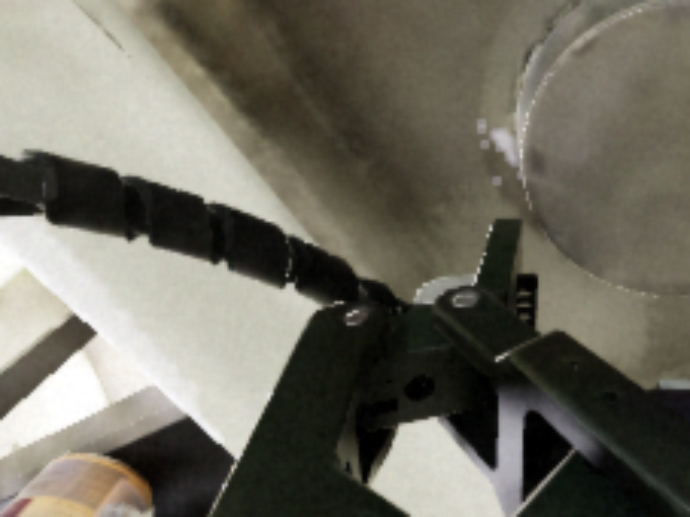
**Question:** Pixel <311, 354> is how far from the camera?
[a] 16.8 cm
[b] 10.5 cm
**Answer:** [b] 10.5 cm

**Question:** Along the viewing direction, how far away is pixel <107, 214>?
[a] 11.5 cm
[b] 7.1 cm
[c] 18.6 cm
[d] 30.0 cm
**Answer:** [a] 11.5 cm

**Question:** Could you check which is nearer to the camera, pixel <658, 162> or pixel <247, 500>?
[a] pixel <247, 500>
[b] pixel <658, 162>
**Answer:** [a] pixel <247, 500>

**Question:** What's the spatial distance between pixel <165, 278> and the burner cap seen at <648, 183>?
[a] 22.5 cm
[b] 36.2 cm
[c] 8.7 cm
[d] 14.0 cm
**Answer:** [d] 14.0 cm

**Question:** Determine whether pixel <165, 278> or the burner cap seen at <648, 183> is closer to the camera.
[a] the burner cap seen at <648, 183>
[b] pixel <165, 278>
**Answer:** [a] the burner cap seen at <648, 183>

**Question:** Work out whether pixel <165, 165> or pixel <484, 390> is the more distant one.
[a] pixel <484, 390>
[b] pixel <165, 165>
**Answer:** [b] pixel <165, 165>

